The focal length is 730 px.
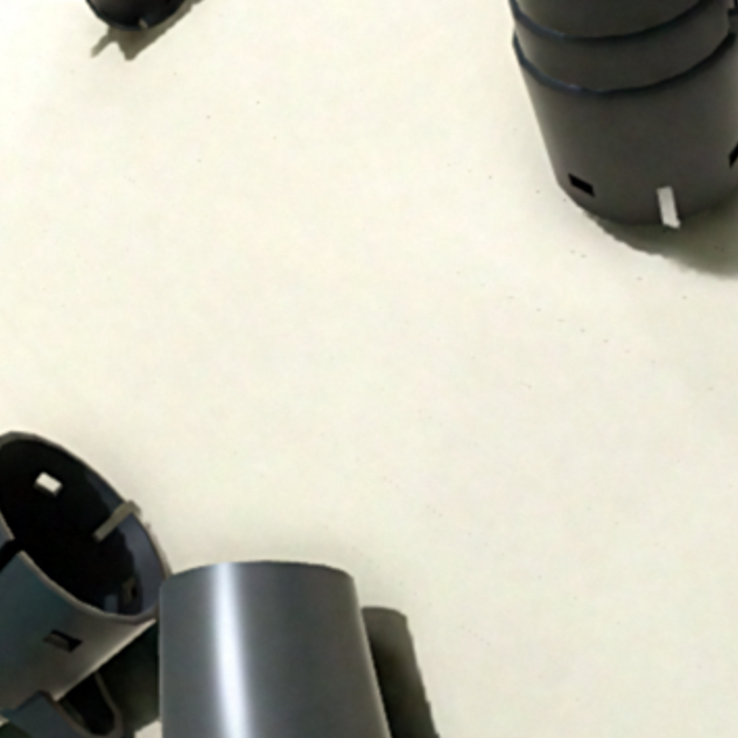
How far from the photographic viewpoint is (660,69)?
0.181 feet

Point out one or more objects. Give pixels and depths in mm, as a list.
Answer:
- stepped sleeve (9, 651): 64 mm

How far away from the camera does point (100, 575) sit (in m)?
0.084

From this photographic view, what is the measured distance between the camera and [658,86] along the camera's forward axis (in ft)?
0.185

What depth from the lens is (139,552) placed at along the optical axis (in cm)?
8.3

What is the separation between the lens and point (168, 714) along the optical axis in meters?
0.054

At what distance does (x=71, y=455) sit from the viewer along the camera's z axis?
3.25 inches

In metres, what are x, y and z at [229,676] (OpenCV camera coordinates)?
(-0.011, 0.024, 0.052)

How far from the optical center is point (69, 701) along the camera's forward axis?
3.09 inches

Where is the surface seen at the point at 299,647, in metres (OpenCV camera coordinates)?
(-0.006, 0.022, 0.054)

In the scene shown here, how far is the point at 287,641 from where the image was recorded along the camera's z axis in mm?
54
